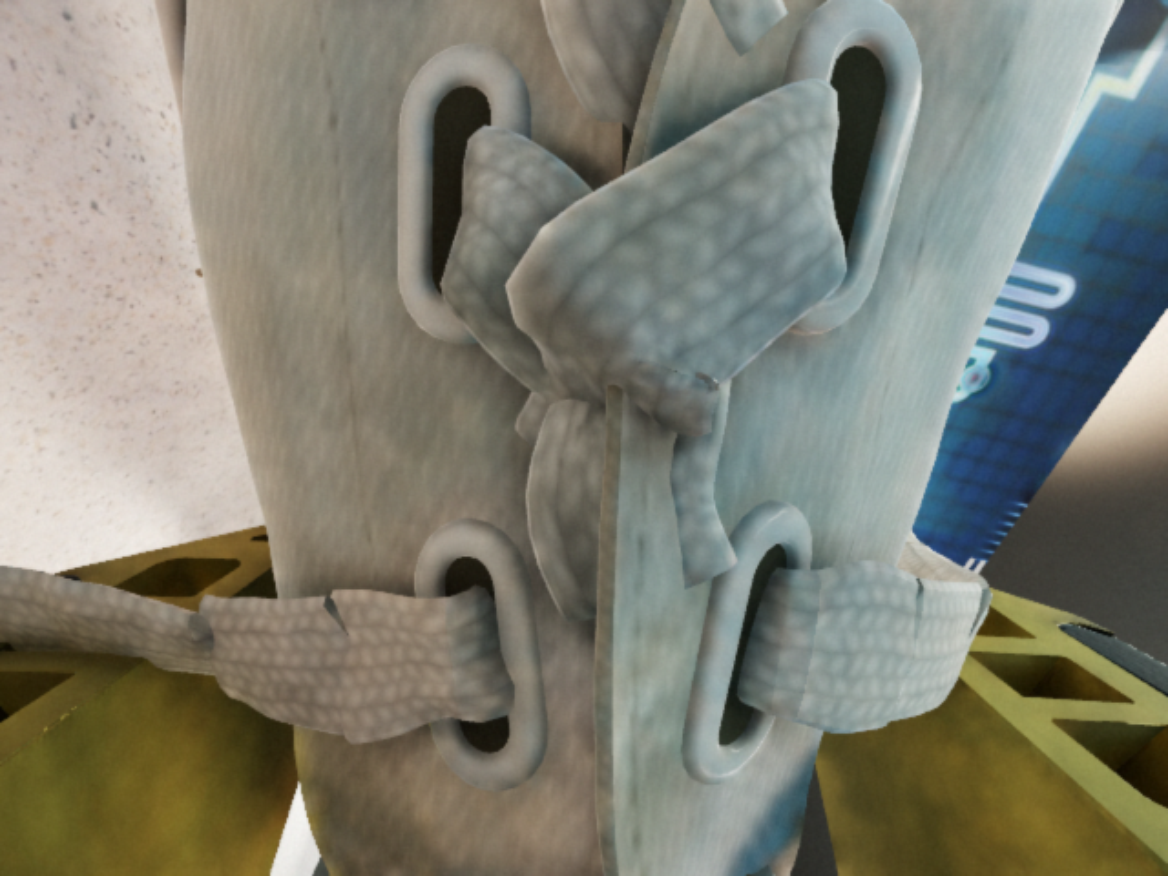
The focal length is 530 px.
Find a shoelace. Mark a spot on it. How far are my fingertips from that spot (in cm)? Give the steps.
Where the fingertips would meet: at (569, 553), depth ≈ 9.7 cm
Shoelace: at (889, 663), depth ≈ 3.9 cm
Forward = object depth - fingertip depth = 3.9 - 9.7 = -5.8 cm
Right of the fingertips ≈ 2.5 cm
Down from the fingertips ≈ -0.4 cm
Straight-line distance = √(forward² + right² + down²) = √((-5.8)² + 2.5² + (-0.4)²) = 6.3 cm
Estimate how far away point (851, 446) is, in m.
0.041
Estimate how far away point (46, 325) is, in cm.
22.1
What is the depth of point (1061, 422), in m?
0.747
